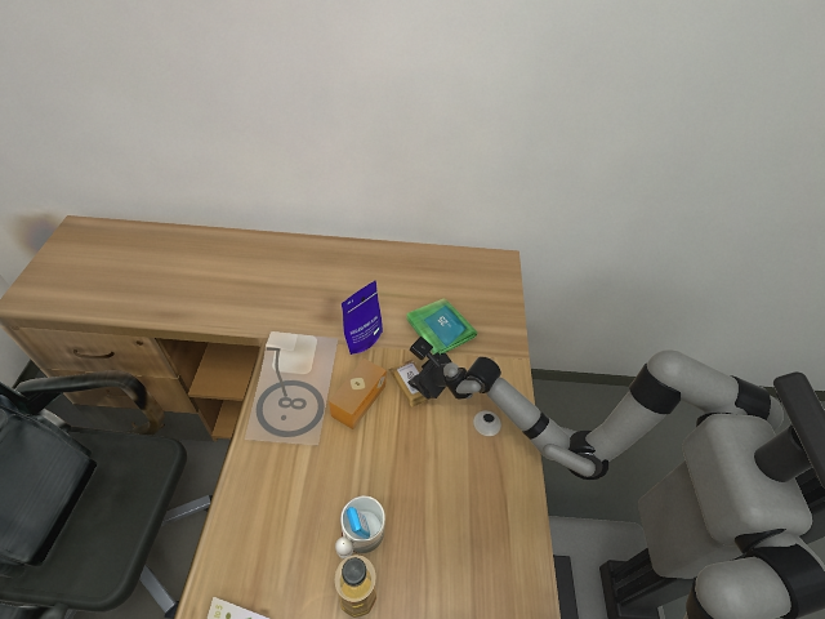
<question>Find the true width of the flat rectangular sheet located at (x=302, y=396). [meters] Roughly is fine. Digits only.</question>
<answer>0.2</answer>
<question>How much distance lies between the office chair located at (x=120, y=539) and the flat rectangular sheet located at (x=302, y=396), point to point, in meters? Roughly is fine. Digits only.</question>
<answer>0.7</answer>
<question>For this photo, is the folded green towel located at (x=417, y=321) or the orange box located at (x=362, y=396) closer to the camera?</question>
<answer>orange box</answer>
